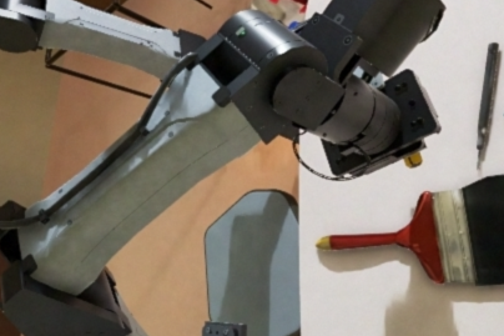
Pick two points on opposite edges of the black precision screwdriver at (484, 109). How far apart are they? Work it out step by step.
Real size ≈ 14.0 cm
Endpoints: (477, 169), (494, 42)
Size in pixels = √((494 - 477)² + (169 - 42)²) = 128 px
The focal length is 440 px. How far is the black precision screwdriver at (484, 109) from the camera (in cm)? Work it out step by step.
Distance = focal length × real size / size in pixels = 440 × 14.0 / 128 = 48.1 cm
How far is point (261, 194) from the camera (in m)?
0.975
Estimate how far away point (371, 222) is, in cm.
55.0
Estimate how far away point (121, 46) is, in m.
0.626
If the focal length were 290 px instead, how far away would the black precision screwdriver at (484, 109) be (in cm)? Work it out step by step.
Distance = focal length × real size / size in pixels = 290 × 14.0 / 128 = 31.7 cm
